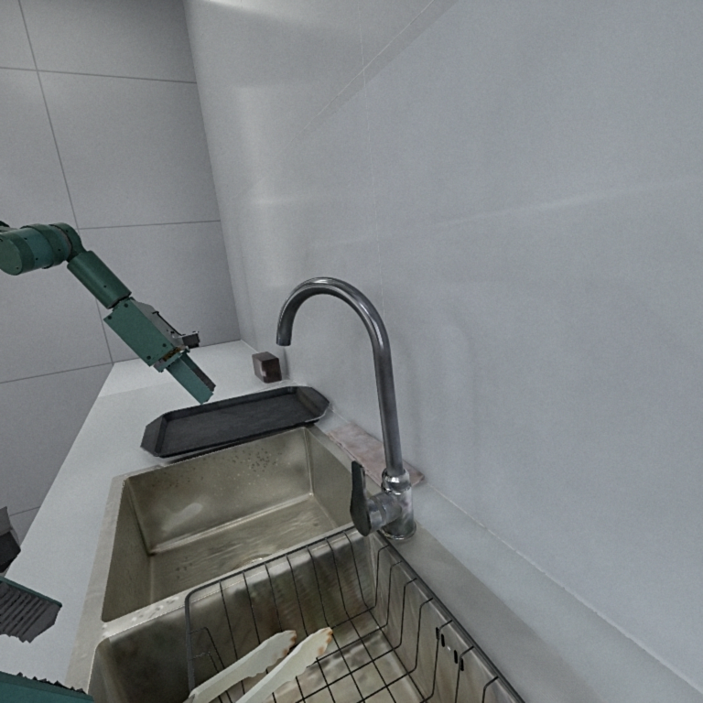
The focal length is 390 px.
Estimate, in the real 3D scene, the distance from the dark brown box at (266, 373) to the black wire rack at (474, 643). Reply in plain English. Approximately 0.990 m.
Estimate, in the real 3D scene, the distance from the black tray at (274, 403) to pixel (206, 282). Reply in plain English. Approximately 1.114 m.
Estimate, in the real 3D scene, the distance from pixel (285, 488) to the grey tap lever at (365, 509). Reply in plain English. Approximately 0.483 m.
Estimate, in the real 3D scene, the distance from pixel (65, 507) to pixel (454, 183). Reply in plain English. Approximately 0.814 m.
Estimate, in the real 3D scene, the distance from pixel (655, 471) to pixel (231, 513). Reply in plain English. Approximately 0.796 m.
